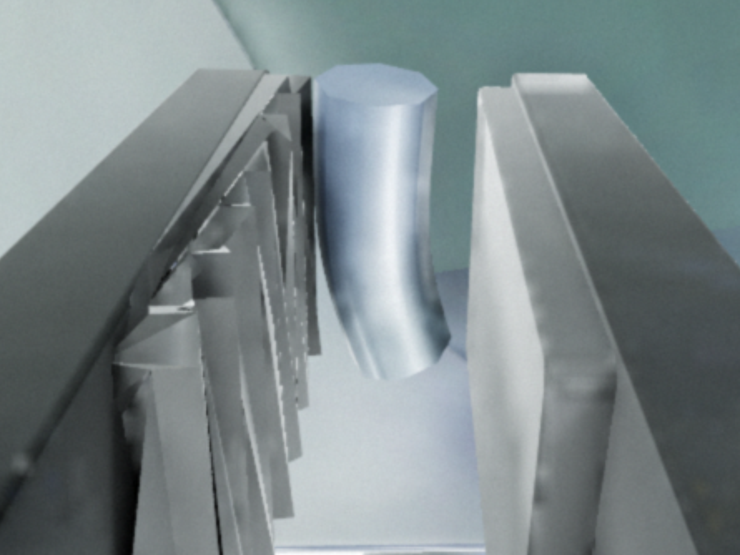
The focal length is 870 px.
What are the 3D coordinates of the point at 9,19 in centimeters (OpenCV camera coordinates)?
(-5.2, -3.7, 13.1)

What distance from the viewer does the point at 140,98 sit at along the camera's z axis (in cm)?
12.9

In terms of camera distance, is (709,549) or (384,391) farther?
(384,391)

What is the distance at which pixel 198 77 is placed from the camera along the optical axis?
75mm

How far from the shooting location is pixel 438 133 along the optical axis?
0.385 ft

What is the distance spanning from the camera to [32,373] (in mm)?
34

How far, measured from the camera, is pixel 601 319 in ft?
0.13

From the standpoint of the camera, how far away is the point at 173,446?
39 millimetres

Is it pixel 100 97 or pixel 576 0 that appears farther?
pixel 100 97

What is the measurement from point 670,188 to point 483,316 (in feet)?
0.07

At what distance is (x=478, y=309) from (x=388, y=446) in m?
0.08

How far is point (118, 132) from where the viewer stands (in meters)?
0.13

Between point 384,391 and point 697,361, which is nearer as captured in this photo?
point 697,361

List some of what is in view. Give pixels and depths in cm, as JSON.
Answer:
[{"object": "bent metal rod", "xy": [393, 266], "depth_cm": 7.5}]

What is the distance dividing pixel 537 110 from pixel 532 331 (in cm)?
3.0

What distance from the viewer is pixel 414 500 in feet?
0.49

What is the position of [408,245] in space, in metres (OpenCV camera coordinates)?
(0.003, -0.003, 0.074)
